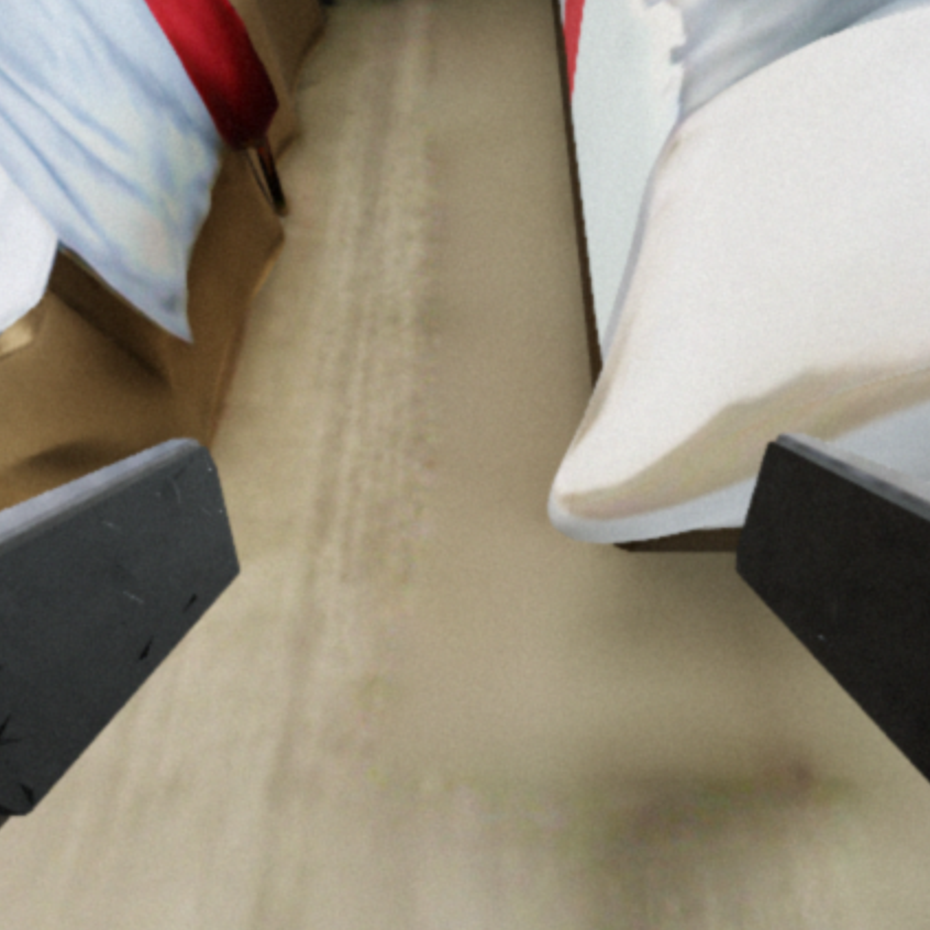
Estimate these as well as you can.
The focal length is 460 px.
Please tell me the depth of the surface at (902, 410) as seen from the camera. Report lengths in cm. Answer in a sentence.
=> The surface at (902, 410) has a depth from the camera of 18.5 cm.
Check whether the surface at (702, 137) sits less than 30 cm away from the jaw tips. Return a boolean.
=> True
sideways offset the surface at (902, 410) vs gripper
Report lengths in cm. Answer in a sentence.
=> The left/right gap between the gripper fingers and the surface at (902, 410) measures 16.8 cm right.
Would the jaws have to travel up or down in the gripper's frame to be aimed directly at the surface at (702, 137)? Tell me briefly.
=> It's up in the gripper's frame.
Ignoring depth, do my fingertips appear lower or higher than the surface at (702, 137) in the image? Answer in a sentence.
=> The fingertips are lower in the image.
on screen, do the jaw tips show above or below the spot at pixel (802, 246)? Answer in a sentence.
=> In the photo, the jaw tips are below the spot at pixel (802, 246).
